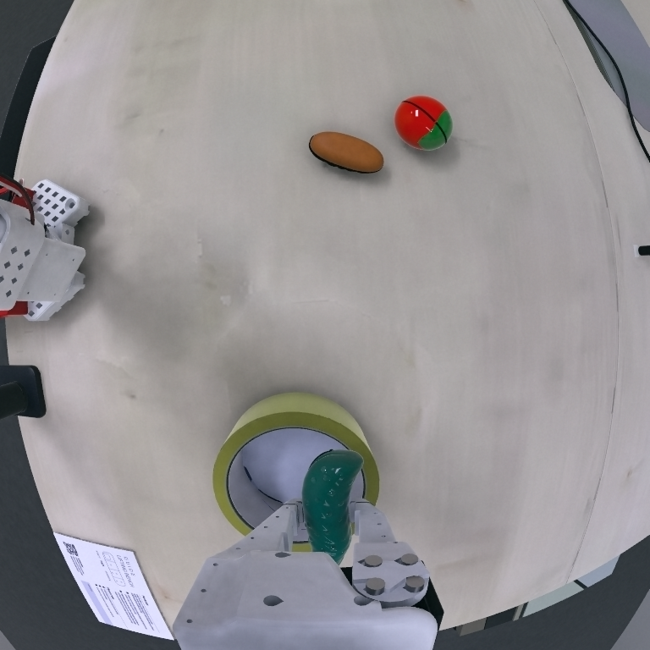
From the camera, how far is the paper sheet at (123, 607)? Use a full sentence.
The scene depth at the paper sheet at (123, 607) is 222 millimetres.
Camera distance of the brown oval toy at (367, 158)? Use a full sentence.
The camera sees the brown oval toy at (367, 158) at a depth of 195 millimetres.
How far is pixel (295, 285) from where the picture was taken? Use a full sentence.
The range from the camera to pixel (295, 285) is 219 millimetres.
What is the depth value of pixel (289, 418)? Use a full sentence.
The distance between the lens and pixel (289, 418) is 175 millimetres.
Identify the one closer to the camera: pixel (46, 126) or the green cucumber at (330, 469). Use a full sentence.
Of pixel (46, 126) and the green cucumber at (330, 469), the camera is closer to the green cucumber at (330, 469).
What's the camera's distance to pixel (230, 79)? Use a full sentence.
The z-distance from the camera to pixel (230, 79) is 209 millimetres.
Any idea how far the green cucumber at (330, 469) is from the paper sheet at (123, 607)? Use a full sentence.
The distance separating the green cucumber at (330, 469) and the paper sheet at (123, 607) is roughly 332 millimetres.
